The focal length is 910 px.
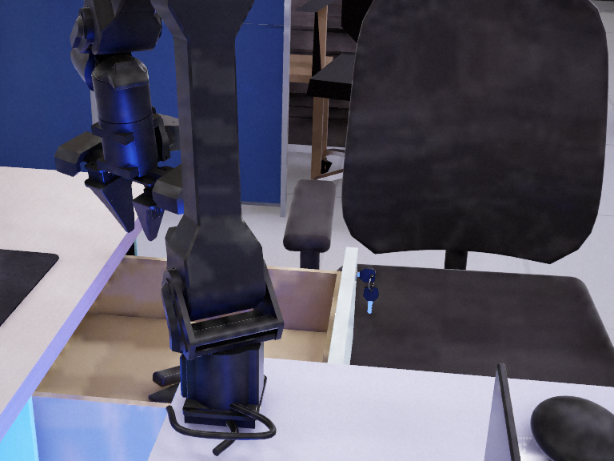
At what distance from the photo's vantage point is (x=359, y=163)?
5.352ft

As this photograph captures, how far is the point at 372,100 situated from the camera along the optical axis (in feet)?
5.288

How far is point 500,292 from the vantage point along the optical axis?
164.0 cm

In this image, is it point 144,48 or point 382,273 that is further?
point 382,273

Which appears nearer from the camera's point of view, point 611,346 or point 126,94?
point 126,94

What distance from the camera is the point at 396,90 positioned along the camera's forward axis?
1.619 meters

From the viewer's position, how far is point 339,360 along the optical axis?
1.021m

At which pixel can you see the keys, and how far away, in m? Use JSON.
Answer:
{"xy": [370, 296], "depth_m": 1.269}

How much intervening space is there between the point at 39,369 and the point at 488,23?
1.068 metres

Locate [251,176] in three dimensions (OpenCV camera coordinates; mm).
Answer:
(-185, -180, 3032)

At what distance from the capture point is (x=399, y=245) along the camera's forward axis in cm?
172.0

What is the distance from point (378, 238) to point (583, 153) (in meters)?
0.396

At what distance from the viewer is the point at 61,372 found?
1201 millimetres

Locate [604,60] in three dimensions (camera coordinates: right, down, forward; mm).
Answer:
(515, -294, 1576)

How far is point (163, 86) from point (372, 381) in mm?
2233

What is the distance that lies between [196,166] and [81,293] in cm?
33.7

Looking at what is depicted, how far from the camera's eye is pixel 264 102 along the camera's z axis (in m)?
2.922

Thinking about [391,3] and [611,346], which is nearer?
[611,346]
